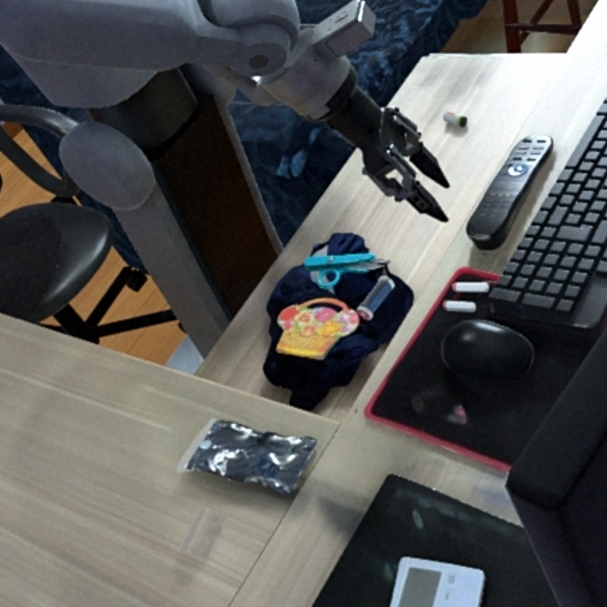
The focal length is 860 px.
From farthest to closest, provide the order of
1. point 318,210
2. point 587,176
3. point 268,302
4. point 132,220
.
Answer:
point 132,220 > point 318,210 > point 268,302 > point 587,176

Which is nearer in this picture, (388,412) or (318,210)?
(388,412)

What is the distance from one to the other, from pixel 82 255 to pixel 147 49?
1.323 m

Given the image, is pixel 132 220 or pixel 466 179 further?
pixel 132 220

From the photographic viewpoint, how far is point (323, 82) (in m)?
0.822

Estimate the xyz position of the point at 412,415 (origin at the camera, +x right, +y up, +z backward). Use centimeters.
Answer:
(10.8, -11.0, -85.3)

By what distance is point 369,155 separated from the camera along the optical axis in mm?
873

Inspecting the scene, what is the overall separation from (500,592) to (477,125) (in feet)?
2.512

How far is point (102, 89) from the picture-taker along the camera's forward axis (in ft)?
3.791

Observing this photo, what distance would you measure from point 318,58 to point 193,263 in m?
0.640

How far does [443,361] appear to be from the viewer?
34.72 inches

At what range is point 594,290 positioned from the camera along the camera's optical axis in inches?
33.13

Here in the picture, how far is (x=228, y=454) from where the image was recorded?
0.902 metres

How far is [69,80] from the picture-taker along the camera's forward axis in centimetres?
115.9

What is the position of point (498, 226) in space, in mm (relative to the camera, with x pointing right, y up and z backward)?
(219, 86, -948)

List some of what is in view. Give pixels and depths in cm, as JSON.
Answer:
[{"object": "black keyboard", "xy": [599, 226], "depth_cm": 88.4}, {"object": "black computer mouse", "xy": [471, 353], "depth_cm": 83.5}, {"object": "remote control", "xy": [506, 190], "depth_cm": 98.7}, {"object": "white digital timer", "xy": [421, 602], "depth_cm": 69.8}, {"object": "shiny dark pouch", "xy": [234, 459], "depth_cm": 89.5}]

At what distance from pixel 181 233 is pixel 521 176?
573 millimetres

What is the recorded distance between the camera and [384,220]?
1203 millimetres
